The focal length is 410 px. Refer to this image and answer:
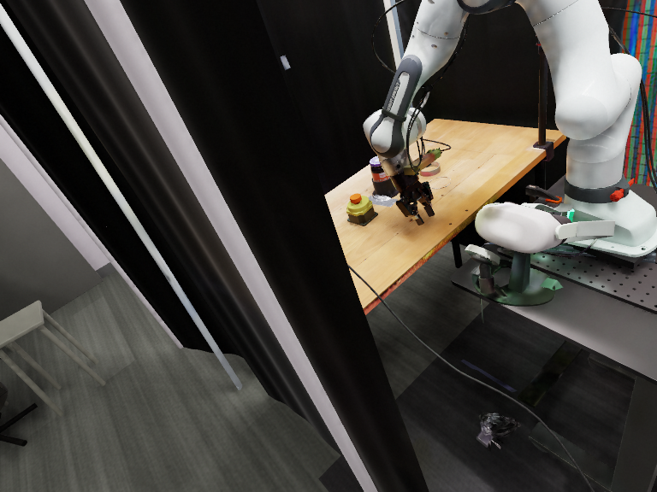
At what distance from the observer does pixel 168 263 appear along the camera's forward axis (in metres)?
1.929

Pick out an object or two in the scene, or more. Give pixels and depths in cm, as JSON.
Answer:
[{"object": "emergency stop button", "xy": [360, 210], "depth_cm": 137.0}, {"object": "white vr headset", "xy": [517, 227], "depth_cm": 86.8}]

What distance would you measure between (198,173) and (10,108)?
1.594m

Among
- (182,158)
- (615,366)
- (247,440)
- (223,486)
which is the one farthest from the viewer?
(247,440)

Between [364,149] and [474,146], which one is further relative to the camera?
[364,149]

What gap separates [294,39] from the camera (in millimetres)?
1654

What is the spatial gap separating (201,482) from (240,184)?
1634 mm

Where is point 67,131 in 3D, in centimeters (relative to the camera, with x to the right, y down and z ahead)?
(-100.1, -43.7, 155.9)

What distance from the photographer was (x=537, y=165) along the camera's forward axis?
155.4 centimetres

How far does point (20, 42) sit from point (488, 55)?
5.282ft

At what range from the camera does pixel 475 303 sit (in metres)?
2.089

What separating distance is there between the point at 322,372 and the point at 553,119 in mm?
1389

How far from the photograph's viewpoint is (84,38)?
84.0 centimetres

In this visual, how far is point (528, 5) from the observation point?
0.795m

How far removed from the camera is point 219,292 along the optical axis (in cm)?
145.6

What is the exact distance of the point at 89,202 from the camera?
182.6 cm

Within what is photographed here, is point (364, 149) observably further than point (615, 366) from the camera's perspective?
Yes

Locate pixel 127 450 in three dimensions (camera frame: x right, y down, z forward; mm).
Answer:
(-994, 1015, 2017)
